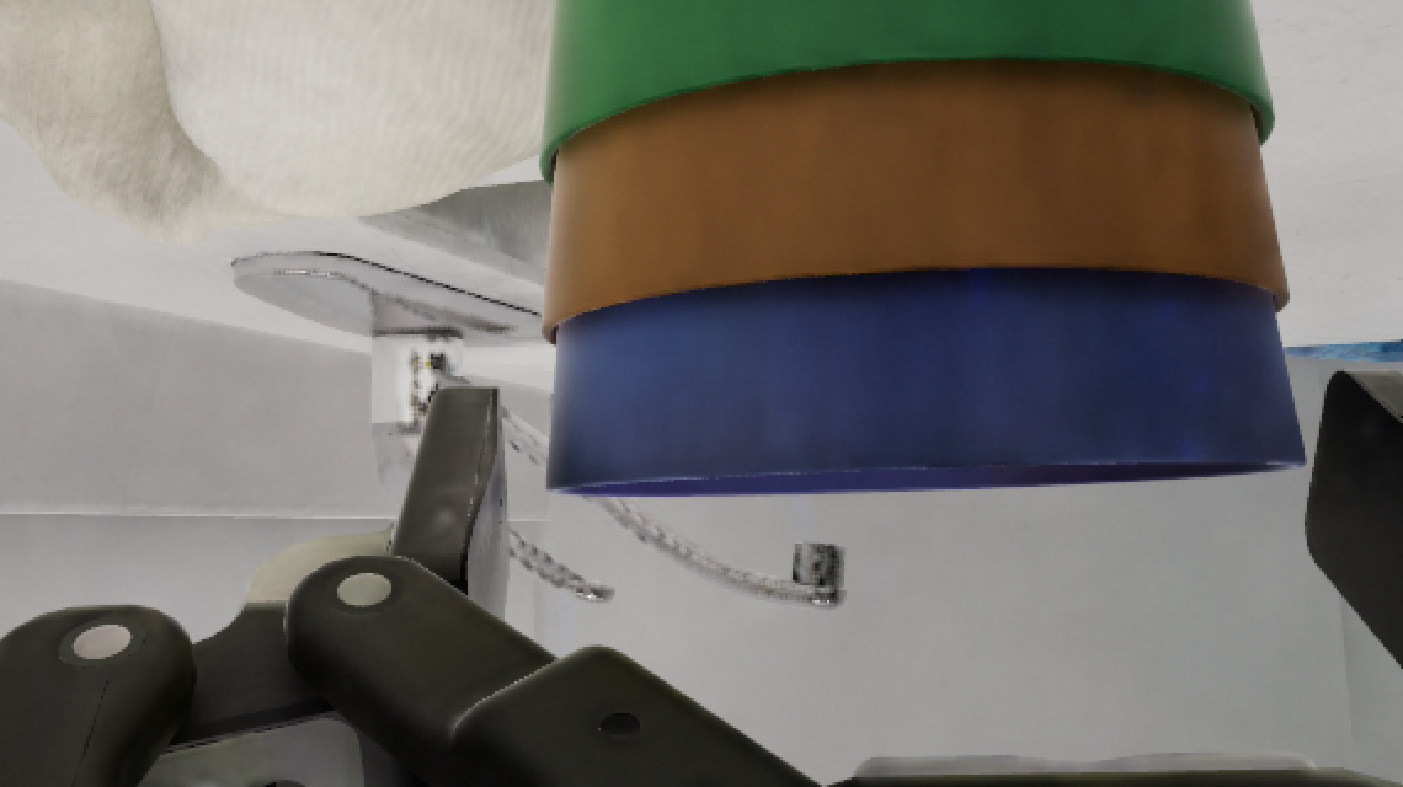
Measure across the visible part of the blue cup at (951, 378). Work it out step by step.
True size ~ 6.8 cm
Opposite edges: (553, 394), (1286, 366)
Size in pixels = sqrt((1286 - 553)**2 + (394 - 366)**2) = 734 px
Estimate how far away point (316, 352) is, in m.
0.901
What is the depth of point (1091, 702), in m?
1.362
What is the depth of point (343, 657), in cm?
10.7
